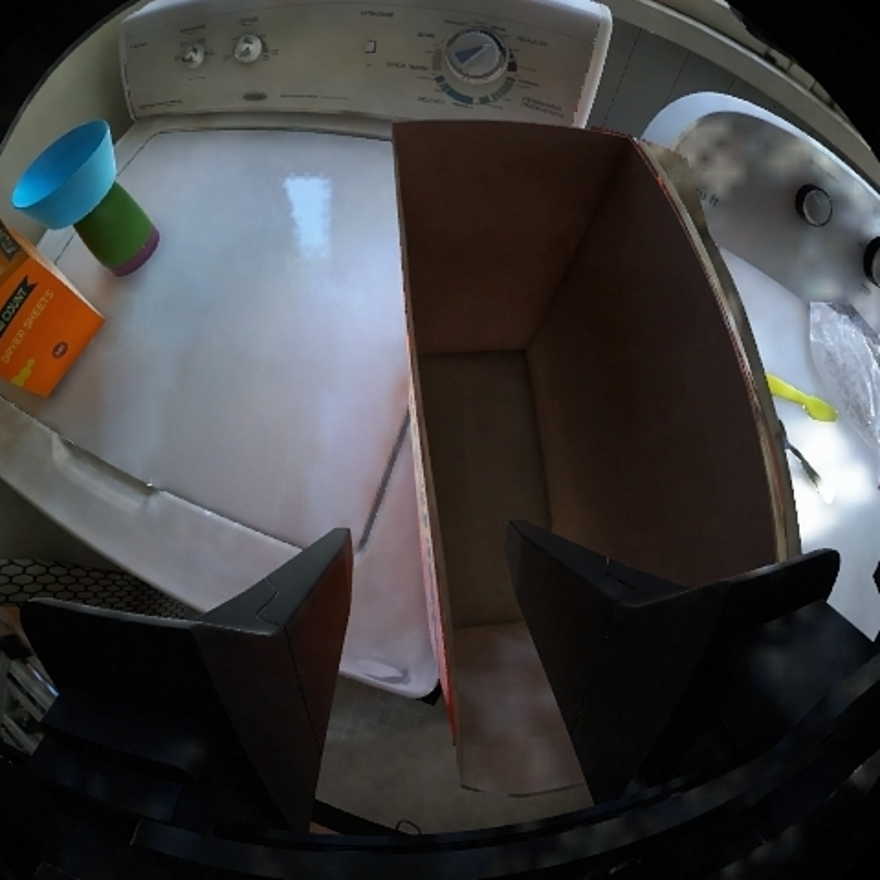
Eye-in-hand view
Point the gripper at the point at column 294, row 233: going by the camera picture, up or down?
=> up
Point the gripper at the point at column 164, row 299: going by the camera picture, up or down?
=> up
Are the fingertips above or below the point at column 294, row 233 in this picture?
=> below
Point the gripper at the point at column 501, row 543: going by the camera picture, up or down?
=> down
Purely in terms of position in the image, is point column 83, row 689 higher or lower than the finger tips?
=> lower
